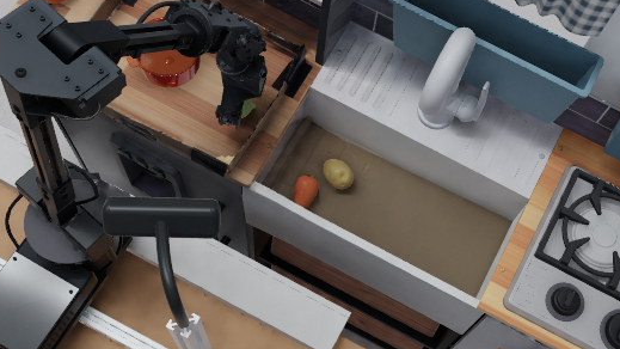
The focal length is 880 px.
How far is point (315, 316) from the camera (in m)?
1.05
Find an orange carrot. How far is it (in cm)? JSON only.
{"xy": [305, 193], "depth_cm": 118.1}
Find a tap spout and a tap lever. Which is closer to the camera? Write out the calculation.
Tap spout: pixel (442, 73), depth ≈ 93.3 cm
Tap lever: pixel (471, 104), depth ≈ 109.6 cm
Depths: 93.3 < 109.6
Answer: tap spout
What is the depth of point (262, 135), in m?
1.13
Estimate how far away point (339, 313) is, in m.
1.06
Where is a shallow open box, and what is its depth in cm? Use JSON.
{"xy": [202, 157], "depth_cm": 109.3}
